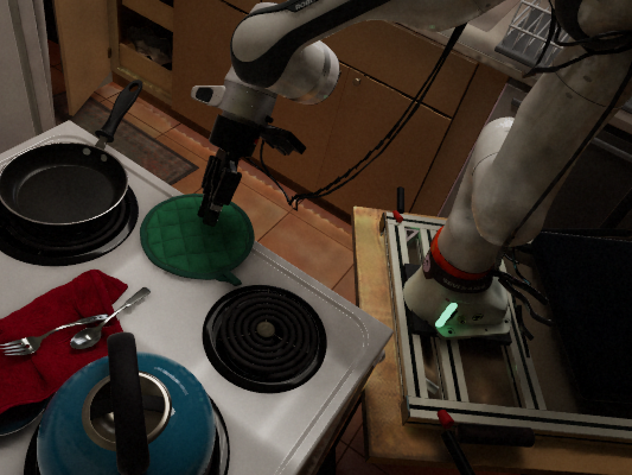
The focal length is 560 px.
### What's the distance between the open cupboard door seen at (71, 23) and the green round pot holder seen at (161, 235)? Tell me briefly.
About 160 centimeters, straight-line.

### Along the viewing direction, how far away is the open cupboard door seen at (71, 23)? Tell me briefly.
Maybe 214 centimeters.

### For this image, is the blue kettle seen at (176, 444) less than 30 centimeters away from the camera?
no

### Depth estimate for the green round pot holder seen at (161, 235), please. Tell me briefly.
Somewhere near 95 centimeters.

### How much depth separates the metal utensil seen at (36, 342) from the spot at pixel (629, 434)? Answer in a sentence.
Depth difference is 29 centimeters.

### How long would a straight line from the metal utensil seen at (36, 342) to the blue kettle seen at (176, 444) be? Answer in a sentence.
That's roughly 27 centimeters.

### I want to know how far the black frying pan seen at (63, 201) is from the camera. Tell me briefly.
Around 95 centimeters.

